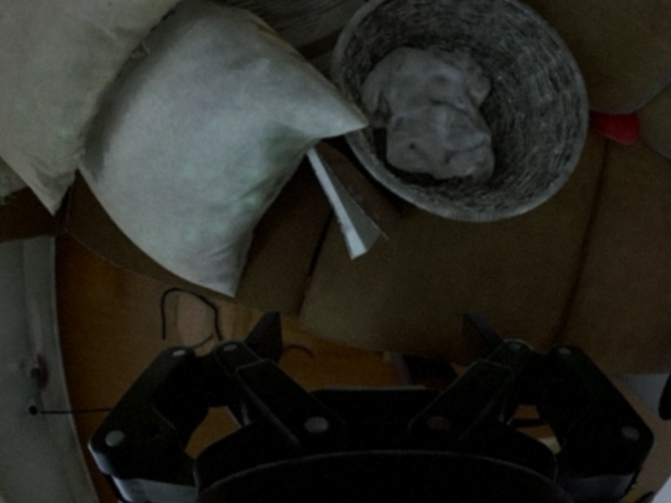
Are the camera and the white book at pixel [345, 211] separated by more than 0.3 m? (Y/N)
Y.
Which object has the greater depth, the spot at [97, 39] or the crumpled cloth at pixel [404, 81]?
The crumpled cloth at pixel [404, 81].
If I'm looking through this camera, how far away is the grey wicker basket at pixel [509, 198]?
Roughly 0.353 m.
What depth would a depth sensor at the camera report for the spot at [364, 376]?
Roughly 1.153 m.
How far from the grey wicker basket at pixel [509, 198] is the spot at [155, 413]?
Roughly 0.381 m.
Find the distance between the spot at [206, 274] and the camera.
Roughly 0.521 m.
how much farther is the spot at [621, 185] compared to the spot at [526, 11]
Roughly 0.302 m.
